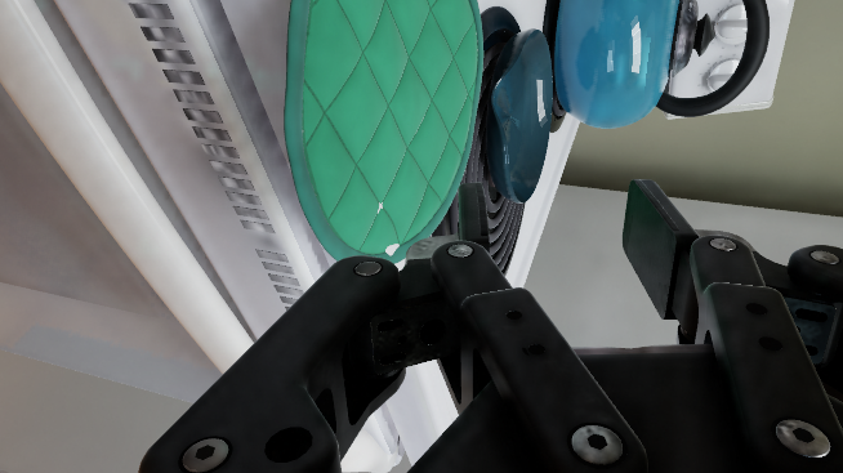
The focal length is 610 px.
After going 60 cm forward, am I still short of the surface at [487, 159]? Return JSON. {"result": false}
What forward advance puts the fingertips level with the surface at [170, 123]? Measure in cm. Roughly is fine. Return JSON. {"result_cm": 13}
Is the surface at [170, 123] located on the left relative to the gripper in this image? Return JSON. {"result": true}
